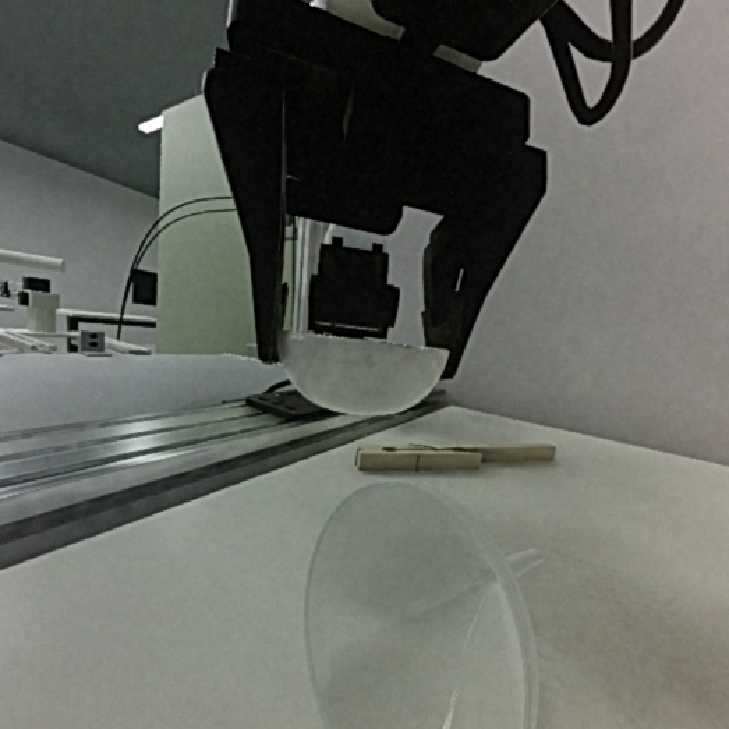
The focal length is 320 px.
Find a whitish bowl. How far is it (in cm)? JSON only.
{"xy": [403, 370], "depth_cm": 9.8}
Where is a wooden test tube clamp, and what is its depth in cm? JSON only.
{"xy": [403, 459], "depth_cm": 22.4}
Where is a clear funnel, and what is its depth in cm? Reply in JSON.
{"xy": [390, 650], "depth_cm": 8.9}
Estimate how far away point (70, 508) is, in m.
0.148
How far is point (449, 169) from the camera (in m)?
0.119
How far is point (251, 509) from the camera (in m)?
0.159
